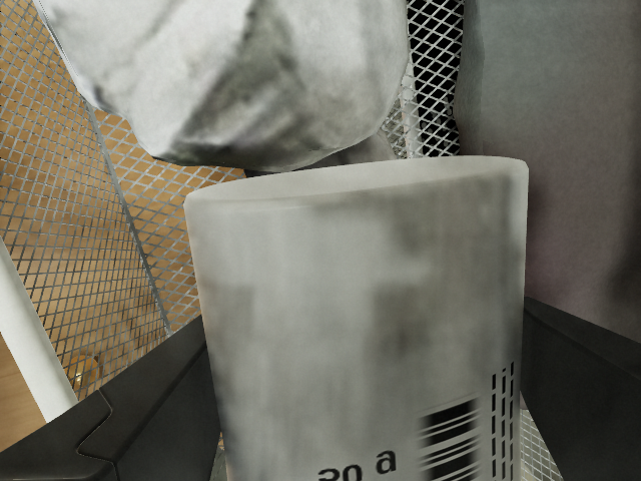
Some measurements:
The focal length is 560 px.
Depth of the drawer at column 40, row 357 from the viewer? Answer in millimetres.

179mm

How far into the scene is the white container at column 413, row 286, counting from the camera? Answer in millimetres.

79mm

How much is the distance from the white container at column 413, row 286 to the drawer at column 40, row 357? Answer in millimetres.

147mm

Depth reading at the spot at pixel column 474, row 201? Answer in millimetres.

81mm

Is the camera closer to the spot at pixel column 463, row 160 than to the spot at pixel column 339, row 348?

No

